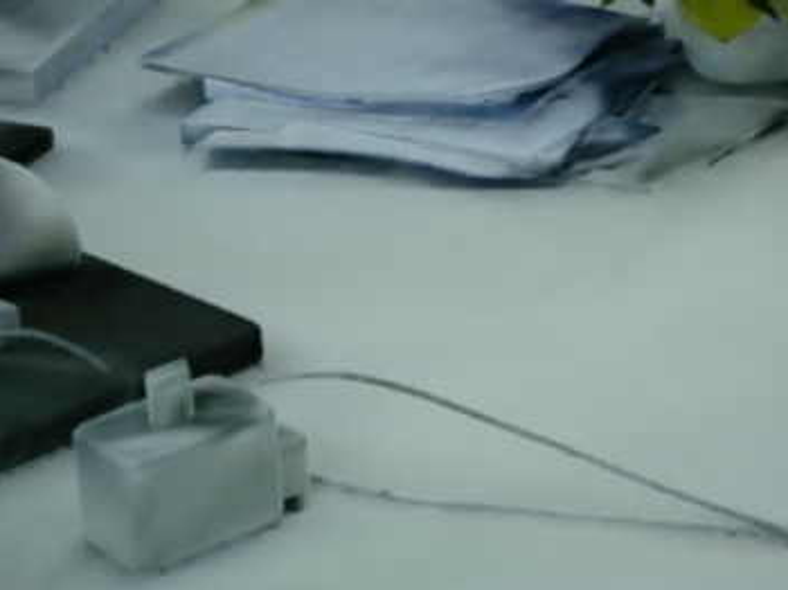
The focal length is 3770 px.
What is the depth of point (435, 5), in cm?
270.7
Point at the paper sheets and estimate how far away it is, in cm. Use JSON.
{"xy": [597, 82], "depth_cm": 259.2}
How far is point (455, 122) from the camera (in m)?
2.539
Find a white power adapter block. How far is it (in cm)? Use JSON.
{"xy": [181, 478], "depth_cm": 201.0}
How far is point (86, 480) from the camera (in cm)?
202.7
